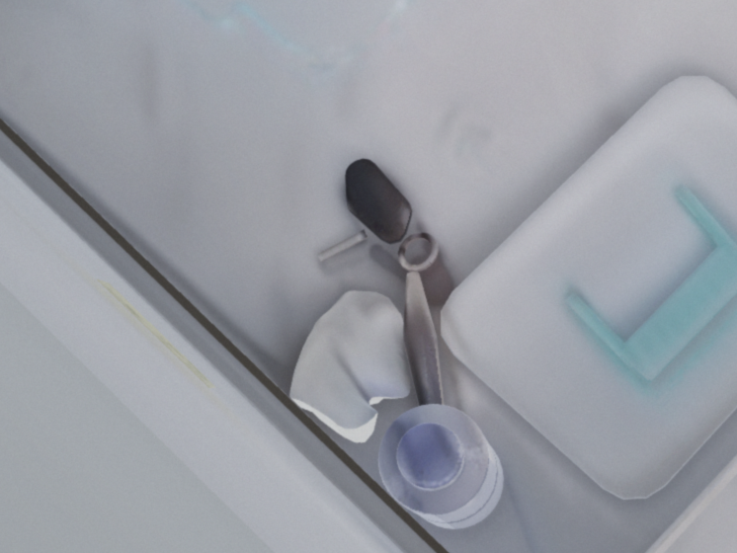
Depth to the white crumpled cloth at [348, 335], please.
Approximately 5.7 ft.
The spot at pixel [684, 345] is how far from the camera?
I'd say 5.6 ft.
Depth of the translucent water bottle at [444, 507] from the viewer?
Close to 5.1 ft.
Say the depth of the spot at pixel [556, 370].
That's 5.6 ft.
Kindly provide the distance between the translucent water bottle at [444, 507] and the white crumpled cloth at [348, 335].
That's roughly 0.7 ft.
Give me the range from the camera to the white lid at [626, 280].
The depth is 5.7 ft.
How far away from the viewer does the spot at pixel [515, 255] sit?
Depth: 5.7 ft.
